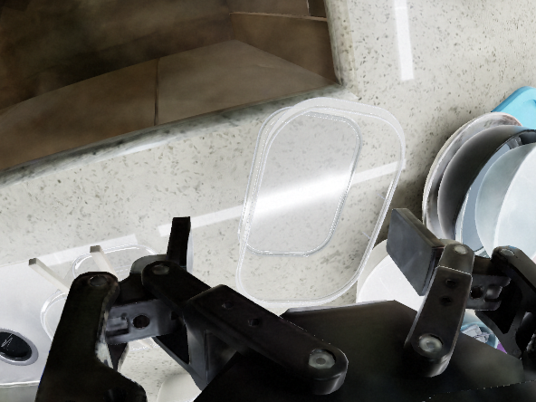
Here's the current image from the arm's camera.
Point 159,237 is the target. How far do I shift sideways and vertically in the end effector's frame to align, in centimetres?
Shift 8.6 centimetres left and 10.2 centimetres down.
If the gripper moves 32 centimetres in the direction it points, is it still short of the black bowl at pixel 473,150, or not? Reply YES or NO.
NO
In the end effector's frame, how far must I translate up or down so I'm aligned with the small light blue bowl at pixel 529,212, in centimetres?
You'd move 8.5 centimetres down.
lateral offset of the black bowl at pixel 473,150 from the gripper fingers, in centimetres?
22.2 centimetres right or so.
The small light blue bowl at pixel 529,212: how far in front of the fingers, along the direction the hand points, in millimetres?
Around 161 millimetres to go.
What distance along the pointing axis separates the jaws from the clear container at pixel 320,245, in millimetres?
195 millimetres more.
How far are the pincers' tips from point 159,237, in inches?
About 8.7 inches straight-line.
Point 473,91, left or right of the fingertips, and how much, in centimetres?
About 25.1 centimetres right, I think.
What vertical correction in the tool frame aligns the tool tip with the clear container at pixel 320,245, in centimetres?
Move 12.6 centimetres down.
